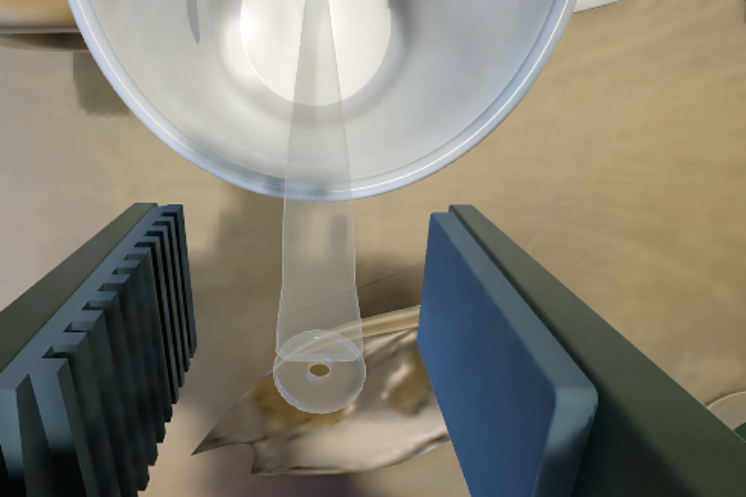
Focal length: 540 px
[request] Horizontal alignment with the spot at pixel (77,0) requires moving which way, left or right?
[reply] Left, judging by the image.
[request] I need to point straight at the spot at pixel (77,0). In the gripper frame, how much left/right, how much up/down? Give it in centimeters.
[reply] Shift 3.8 centimeters to the left and 4.0 centimeters up.
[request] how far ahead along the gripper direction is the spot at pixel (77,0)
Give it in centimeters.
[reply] I'd say 2.8 centimeters.
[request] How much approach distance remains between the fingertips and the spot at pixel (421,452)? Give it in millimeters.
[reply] 131 millimeters.
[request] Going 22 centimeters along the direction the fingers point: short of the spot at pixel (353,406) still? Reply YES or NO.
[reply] NO
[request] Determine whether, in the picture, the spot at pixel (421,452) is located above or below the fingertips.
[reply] The spot at pixel (421,452) appears below the fingertips in the picture.
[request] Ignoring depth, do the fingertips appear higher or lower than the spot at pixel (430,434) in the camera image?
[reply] The fingertips are higher in the camera image.
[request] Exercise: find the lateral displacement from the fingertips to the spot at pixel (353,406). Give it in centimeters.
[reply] It's 2.0 centimeters to the right.
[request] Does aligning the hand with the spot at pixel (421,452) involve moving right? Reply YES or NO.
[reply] YES
